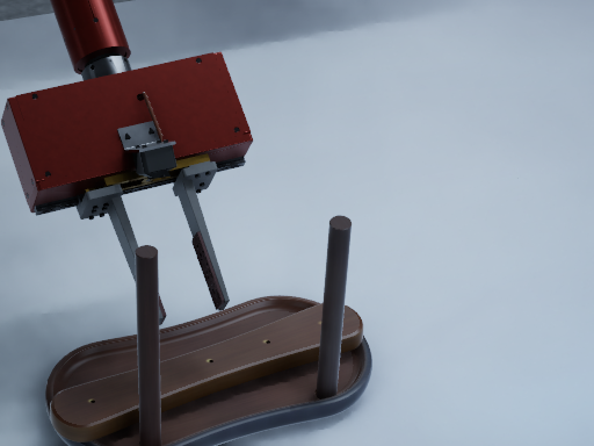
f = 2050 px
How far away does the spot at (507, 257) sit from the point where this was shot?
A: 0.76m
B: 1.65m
B
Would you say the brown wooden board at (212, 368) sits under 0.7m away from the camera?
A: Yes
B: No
B
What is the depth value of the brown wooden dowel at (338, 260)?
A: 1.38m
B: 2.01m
A
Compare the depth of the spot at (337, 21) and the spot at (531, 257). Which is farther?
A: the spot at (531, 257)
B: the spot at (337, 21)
B
